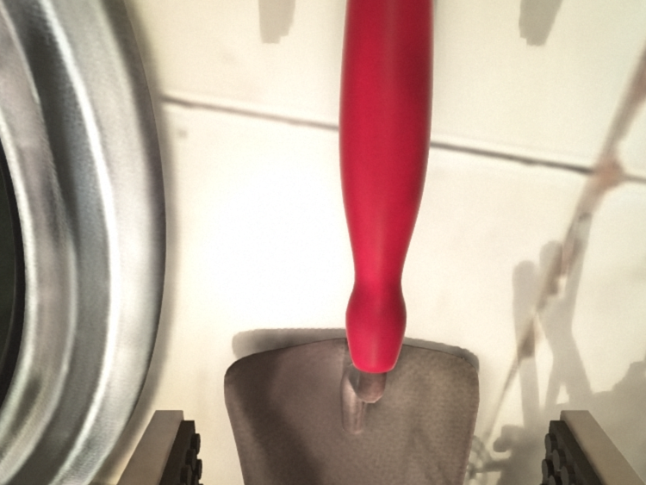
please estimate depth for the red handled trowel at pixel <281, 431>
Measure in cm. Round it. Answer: About 21 centimeters
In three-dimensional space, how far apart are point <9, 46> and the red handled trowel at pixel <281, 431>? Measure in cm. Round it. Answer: About 13 centimeters
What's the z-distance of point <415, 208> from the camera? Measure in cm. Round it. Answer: About 15 centimeters
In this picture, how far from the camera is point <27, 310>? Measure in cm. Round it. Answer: About 21 centimeters
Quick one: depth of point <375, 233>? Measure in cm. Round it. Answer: About 15 centimeters
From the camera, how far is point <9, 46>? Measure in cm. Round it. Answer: About 17 centimeters
